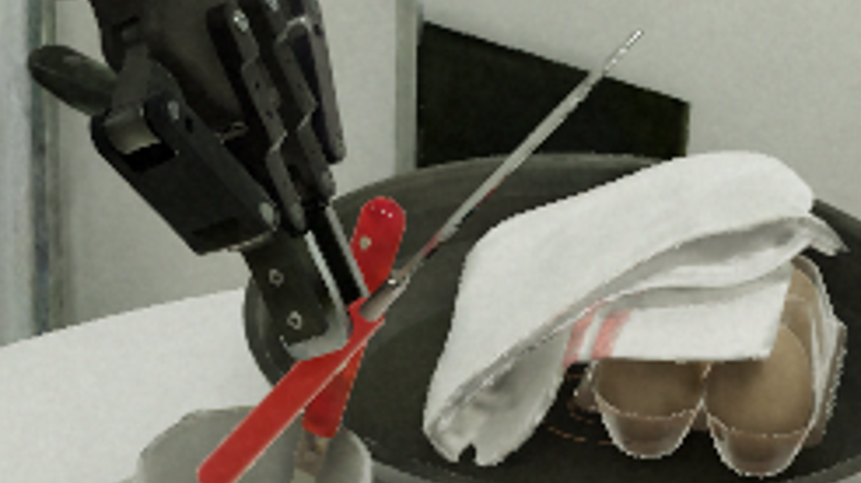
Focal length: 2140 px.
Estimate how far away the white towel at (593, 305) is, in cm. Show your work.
Real size ≈ 18.0 cm
Edge pixels: (437, 367), (815, 217)
Size in the image = √((815 − 437)² + (367 − 217)²) = 407 px
Depth = focal length × real size / size in the image = 2140 × 18.0 / 407 = 94.6 cm
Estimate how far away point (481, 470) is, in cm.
91.1
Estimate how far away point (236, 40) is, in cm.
61.0
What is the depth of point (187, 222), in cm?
60.4
